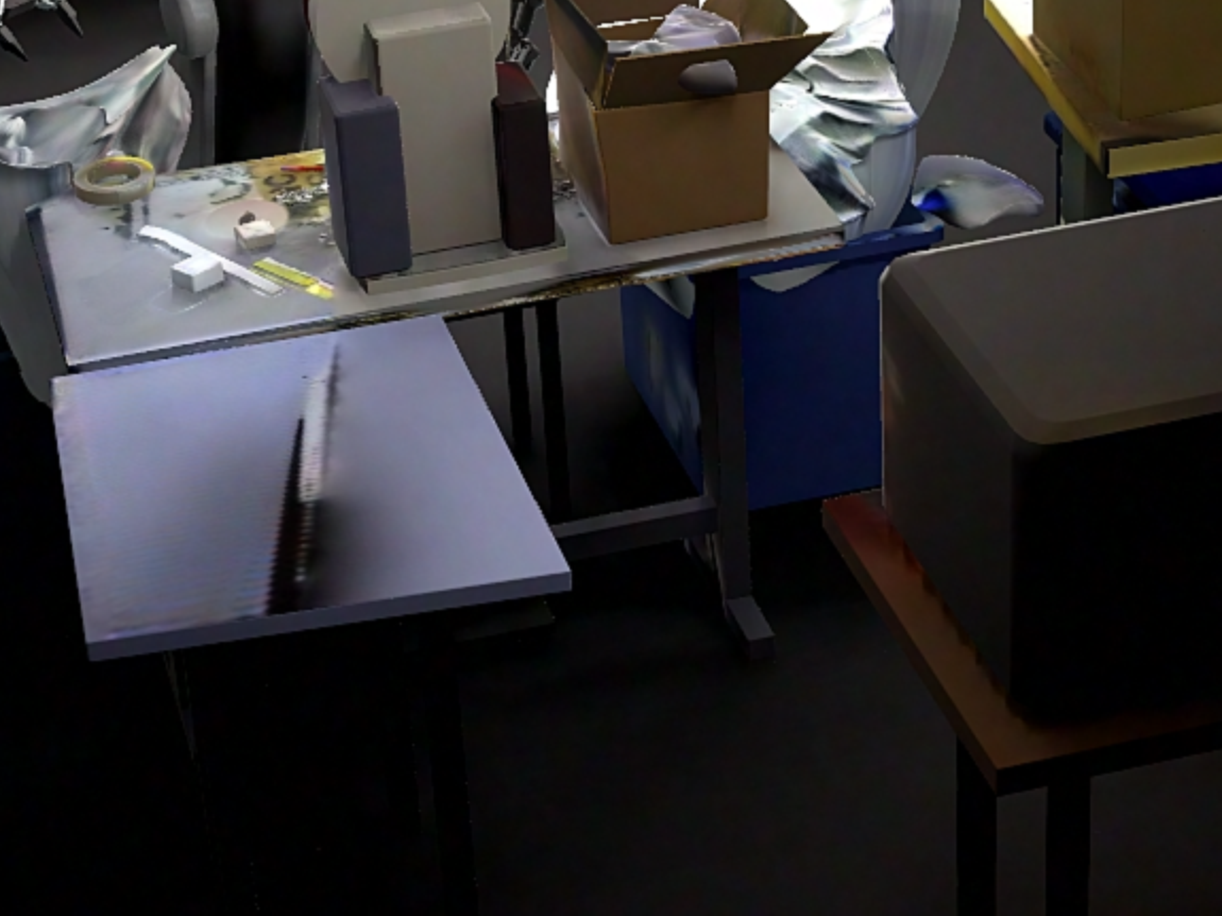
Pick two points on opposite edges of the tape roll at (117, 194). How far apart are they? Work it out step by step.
Physical size ≈ 11.5 cm
Edges: (74, 181), (154, 181)
Size in pixels = 154 − 74 = 80 px
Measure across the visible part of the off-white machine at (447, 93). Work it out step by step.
Physical size ≈ 28.9 cm
Edges: (318, 112), (533, 81)
Size in pixels = √((533 − 318)² + (112 − 81)²) = 217 px
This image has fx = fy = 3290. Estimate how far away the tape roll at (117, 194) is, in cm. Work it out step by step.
Depth = focal length × physical size / size in pixels = 3290 × 11.5 / 80 = 472.9 cm
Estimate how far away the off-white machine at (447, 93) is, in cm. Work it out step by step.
Depth = focal length × physical size / size in pixels = 3290 × 28.9 / 217 = 438.2 cm
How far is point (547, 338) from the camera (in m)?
5.070
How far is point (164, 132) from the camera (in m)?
4.843
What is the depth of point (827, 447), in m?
5.182
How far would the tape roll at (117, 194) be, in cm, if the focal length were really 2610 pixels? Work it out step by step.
Depth = focal length × physical size / size in pixels = 2610 × 11.5 / 80 = 375.2 cm
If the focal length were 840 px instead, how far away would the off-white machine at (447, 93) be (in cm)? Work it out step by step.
Depth = focal length × physical size / size in pixels = 840 × 28.9 / 217 = 111.9 cm
